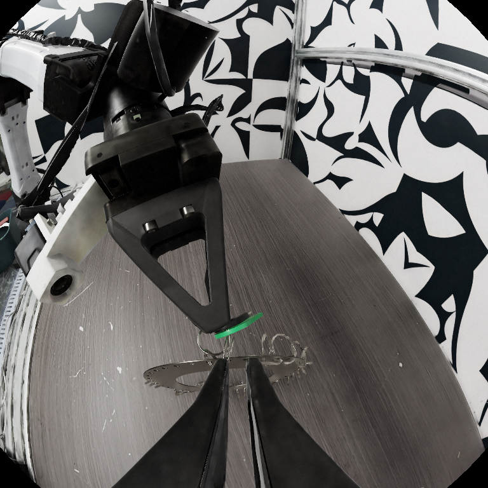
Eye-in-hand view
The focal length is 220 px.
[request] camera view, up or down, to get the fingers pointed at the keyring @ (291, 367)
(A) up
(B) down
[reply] B
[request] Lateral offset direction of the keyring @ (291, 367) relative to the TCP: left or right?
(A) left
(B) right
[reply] B
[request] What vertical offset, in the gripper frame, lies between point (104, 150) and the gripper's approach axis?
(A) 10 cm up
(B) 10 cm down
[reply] A
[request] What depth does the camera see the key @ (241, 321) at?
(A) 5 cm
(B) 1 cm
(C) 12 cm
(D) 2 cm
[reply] C
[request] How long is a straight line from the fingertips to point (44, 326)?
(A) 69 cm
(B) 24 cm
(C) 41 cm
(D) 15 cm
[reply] C
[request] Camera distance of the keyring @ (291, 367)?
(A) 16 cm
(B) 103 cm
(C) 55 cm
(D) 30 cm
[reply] A
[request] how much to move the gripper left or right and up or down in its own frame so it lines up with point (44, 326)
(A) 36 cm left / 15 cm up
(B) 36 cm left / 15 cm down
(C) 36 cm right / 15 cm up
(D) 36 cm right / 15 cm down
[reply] B
